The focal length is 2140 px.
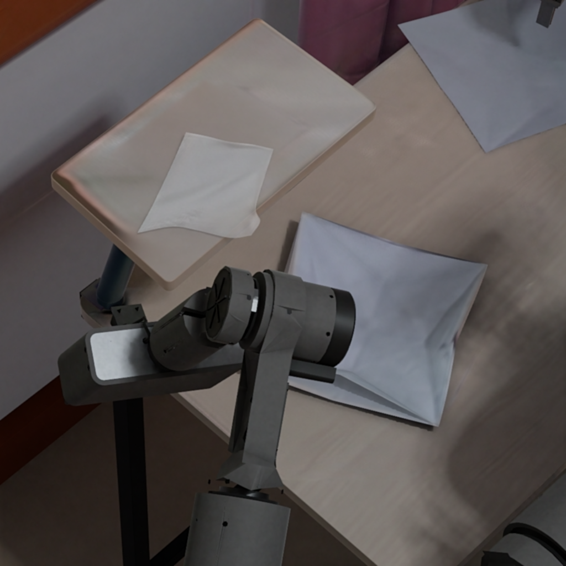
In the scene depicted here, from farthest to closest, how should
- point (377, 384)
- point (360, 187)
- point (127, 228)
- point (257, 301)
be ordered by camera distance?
point (360, 187) → point (377, 384) → point (127, 228) → point (257, 301)

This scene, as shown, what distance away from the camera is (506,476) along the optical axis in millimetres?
2152

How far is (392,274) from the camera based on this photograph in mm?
2274

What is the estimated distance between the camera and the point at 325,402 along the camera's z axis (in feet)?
7.216

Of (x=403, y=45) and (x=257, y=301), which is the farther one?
(x=403, y=45)

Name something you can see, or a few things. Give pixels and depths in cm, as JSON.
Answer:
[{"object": "white cloth", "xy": [197, 198], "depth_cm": 206.9}]

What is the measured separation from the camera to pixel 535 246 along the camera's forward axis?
232.9 centimetres

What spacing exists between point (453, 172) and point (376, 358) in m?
0.275

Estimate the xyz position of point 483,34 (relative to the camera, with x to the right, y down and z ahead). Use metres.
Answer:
(0.235, -0.291, 2.513)

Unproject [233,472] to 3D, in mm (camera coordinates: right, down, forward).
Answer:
(-36, 139, 1566)

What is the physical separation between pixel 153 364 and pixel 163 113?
0.481 m

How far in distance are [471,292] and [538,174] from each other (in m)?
0.205

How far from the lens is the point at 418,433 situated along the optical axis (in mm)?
2180

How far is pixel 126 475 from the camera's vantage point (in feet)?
8.275

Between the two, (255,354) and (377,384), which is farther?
(377,384)

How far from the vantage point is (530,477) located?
7.061 ft

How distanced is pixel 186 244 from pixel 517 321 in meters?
0.416

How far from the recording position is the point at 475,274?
2270 millimetres
